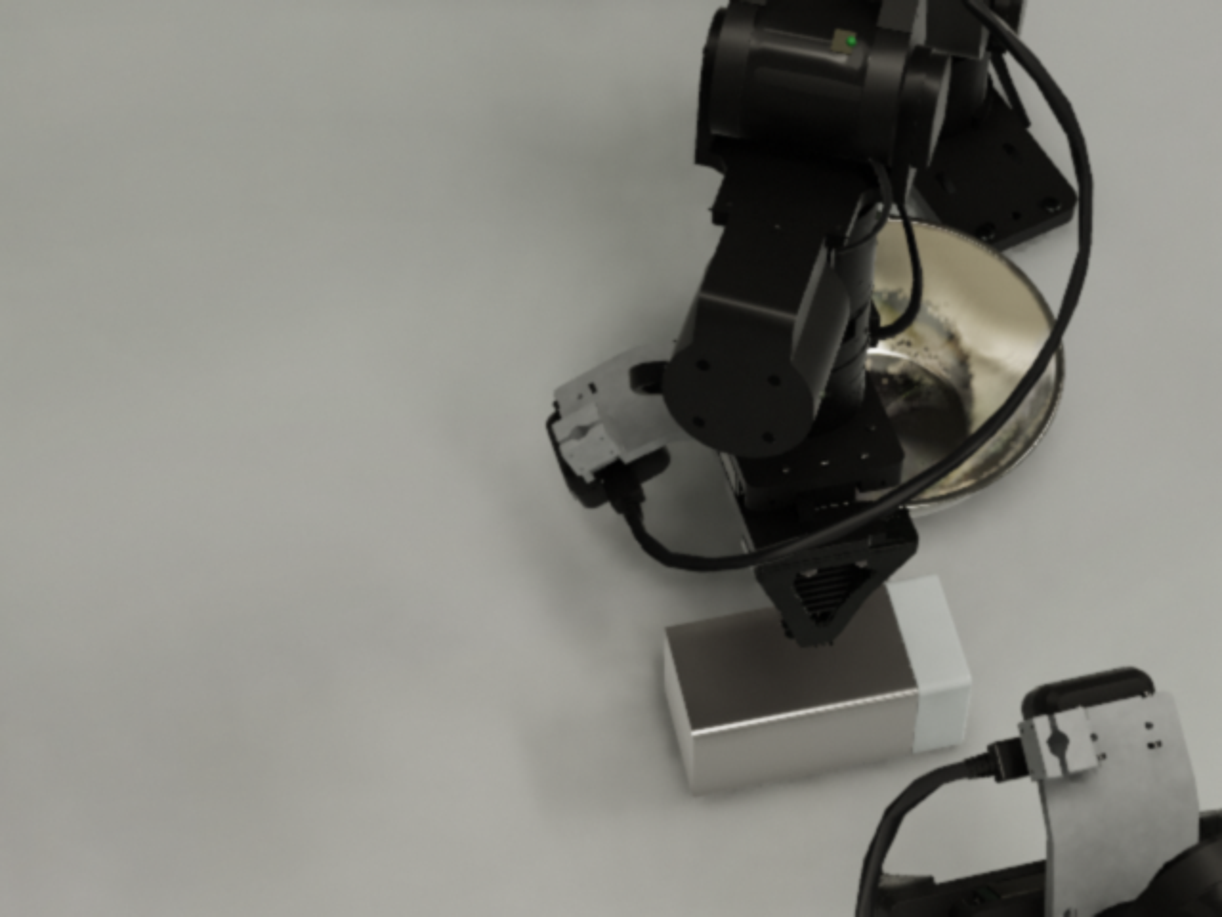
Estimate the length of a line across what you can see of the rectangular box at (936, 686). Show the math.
Real span ~ 8.0 cm
Endpoints: (918, 575), (946, 746)
Span in the image = sqrt((946 - 918)**2 + (746 - 575)**2) = 173 px
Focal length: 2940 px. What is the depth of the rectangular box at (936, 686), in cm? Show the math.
Depth = focal length * real span / span in the image = 2940 * 8.0 / 173 = 136.0 cm
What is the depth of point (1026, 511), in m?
1.404
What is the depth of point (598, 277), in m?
1.489
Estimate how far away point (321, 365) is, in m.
1.462
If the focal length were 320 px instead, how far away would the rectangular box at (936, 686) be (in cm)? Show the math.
Depth = focal length * real span / span in the image = 320 * 8.0 / 173 = 14.8 cm
